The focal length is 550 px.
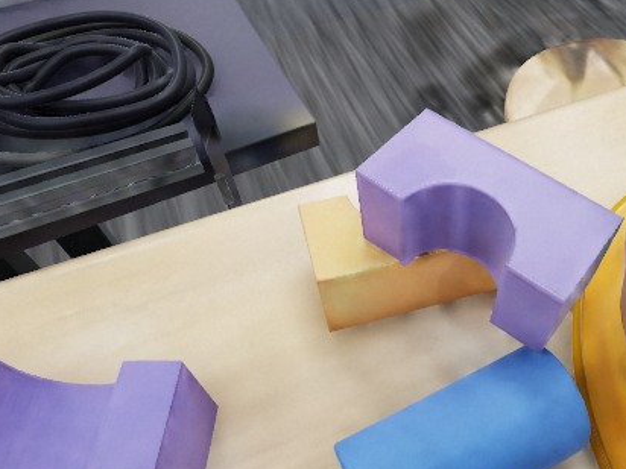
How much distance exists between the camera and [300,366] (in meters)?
0.217

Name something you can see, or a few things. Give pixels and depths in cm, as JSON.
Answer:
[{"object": "blue cylinder block", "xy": [482, 443], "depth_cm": 15.0}, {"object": "purple arch block", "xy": [161, 443], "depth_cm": 16.8}, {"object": "yellow block", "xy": [342, 249], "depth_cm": 20.1}]

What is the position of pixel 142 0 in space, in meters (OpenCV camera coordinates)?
(-0.141, -0.209, 0.568)

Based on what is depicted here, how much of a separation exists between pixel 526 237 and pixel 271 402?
11.4 centimetres

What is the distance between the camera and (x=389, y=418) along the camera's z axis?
16.7 cm

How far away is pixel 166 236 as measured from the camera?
26.8cm

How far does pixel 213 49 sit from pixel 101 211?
17.5 centimetres

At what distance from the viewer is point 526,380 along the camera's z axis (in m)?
0.158

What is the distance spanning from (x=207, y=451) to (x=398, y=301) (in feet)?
0.286

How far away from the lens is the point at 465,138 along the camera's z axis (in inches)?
6.96

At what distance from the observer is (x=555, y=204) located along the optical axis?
15.6cm

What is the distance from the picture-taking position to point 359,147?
1.779m

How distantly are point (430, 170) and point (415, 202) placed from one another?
0.036 feet

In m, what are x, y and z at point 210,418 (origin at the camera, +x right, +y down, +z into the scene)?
(-0.032, 0.067, 0.205)

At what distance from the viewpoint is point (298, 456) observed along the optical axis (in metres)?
0.195
